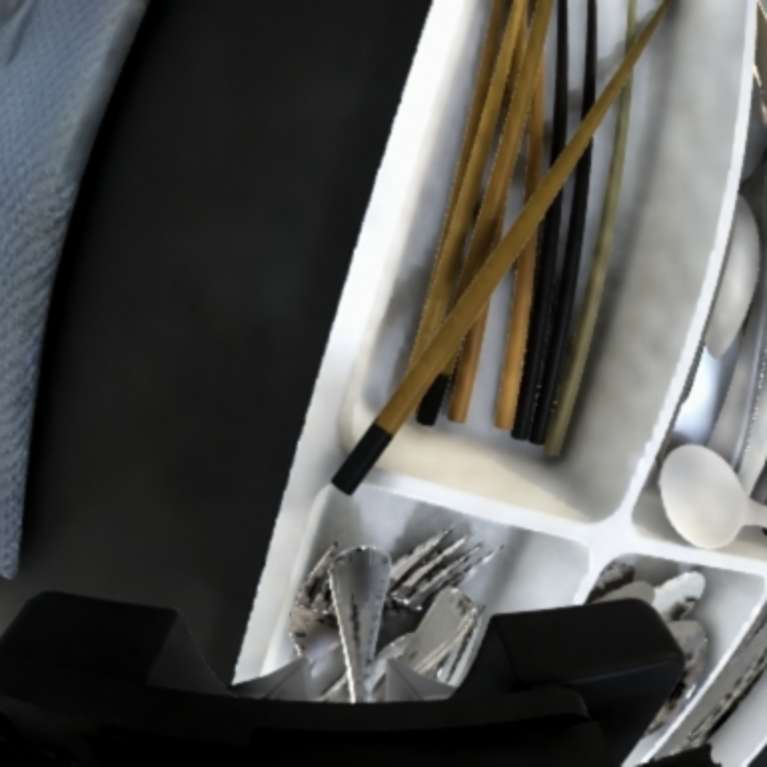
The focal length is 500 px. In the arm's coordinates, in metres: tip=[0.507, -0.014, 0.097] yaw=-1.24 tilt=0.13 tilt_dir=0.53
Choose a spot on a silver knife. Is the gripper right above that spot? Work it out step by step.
Silver knife: at (742, 658)
Where the gripper would land: (350, 635)
Error right in the image ≈ 0.206 m
Error up in the image ≈ -0.063 m
Image right, in the arm's axes = (cos(yaw), sin(yaw)) = (cos(-1.24), sin(-1.24)) = (0.325, -0.946)
Image up, in the arm's axes = (-sin(yaw), cos(yaw)) = (0.946, 0.325)
Move = error right × image right + error up × image up = 0.206 × (0.325, -0.946) + (-0.063) × (0.946, 0.325) = (0.007, -0.215) m
Goal = tip + move = (0.507, -0.014) + (0.007, -0.215) = (0.514, -0.229) m
Length of the move = √(0.007² + (-0.215)²) = 0.215 m
Lined up (within 0.02 m)? 0.215 ≥ 0.02, so no
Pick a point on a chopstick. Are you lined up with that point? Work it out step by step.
Chopstick: at (514, 372)
Where the gripper would land: (350, 635)
Error right in the image ≈ 0.054 m
Error up in the image ≈ 0.087 m
Image right, in the arm's axes = (cos(yaw), sin(yaw)) = (cos(-1.24), sin(-1.24)) = (0.325, -0.946)
Image up, in the arm's axes = (-sin(yaw), cos(yaw)) = (0.946, 0.325)
Move = error right × image right + error up × image up = 0.054 × (0.325, -0.946) + 0.087 × (0.946, 0.325) = (0.100, -0.023) m
Goal = tip + move = (0.507, -0.014) + (0.100, -0.023) = (0.607, -0.037) m
Length of the move = √(0.100² + (-0.023)²) = 0.103 m
Lined up (within 0.02 m)? 0.103 ≥ 0.02, so no
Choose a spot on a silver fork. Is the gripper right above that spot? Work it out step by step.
Silver fork: at (364, 576)
Where the gripper would land: (350, 635)
Error right in the image ≈ 0.005 m
Error up in the image ≈ 0.027 m
Image right, in the arm's axes = (cos(yaw), sin(yaw)) = (cos(-1.24), sin(-1.24)) = (0.325, -0.946)
Image up, in the arm's axes = (-sin(yaw), cos(yaw)) = (0.946, 0.325)
Move = error right × image right + error up × image up = 0.005 × (0.325, -0.946) + 0.027 × (0.946, 0.325) = (0.027, 0.004) m
Goal = tip + move = (0.507, -0.014) + (0.027, 0.004) = (0.534, -0.010) m
Length of the move = √(0.027² + 0.004²) = 0.027 m
Lined up (within 0.02 m)? 0.027 ≥ 0.02, so no
